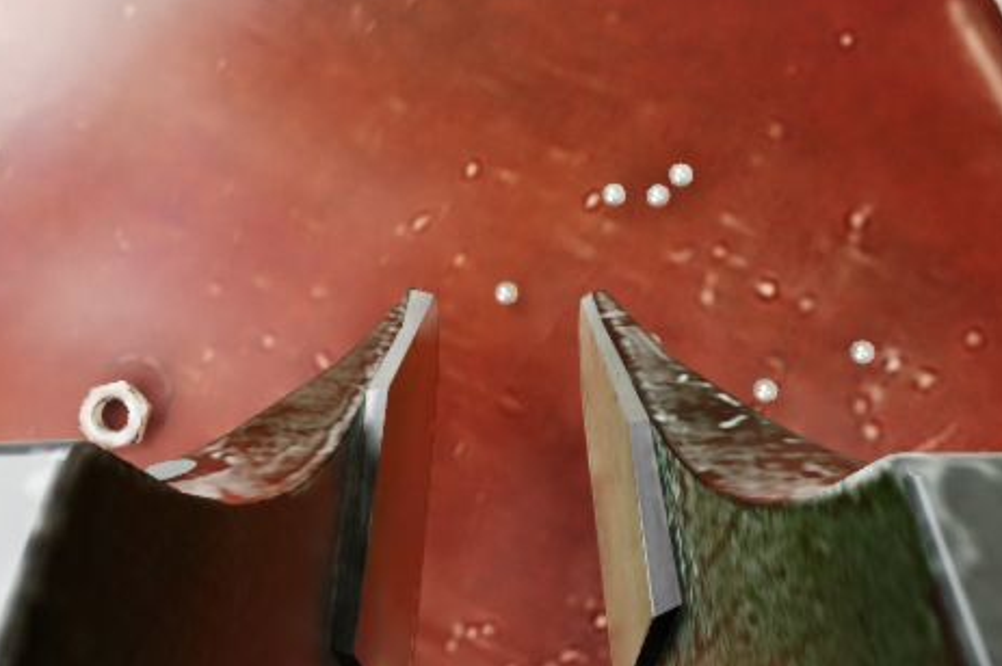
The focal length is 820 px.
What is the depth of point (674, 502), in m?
0.08
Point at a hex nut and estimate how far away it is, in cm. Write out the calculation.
Position in the image: (135, 435)
Endpoints: (84, 404), (144, 424)
Size in pixels = sqrt((144 - 84)^2 + (424 - 404)^2) = 63 px
Physical size ≈ 1.3 cm
Depth = focal length * physical size / size in pixels = 820 * 1.3 / 63 = 16.9 cm
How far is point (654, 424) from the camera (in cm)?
8.5
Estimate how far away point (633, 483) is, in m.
0.09
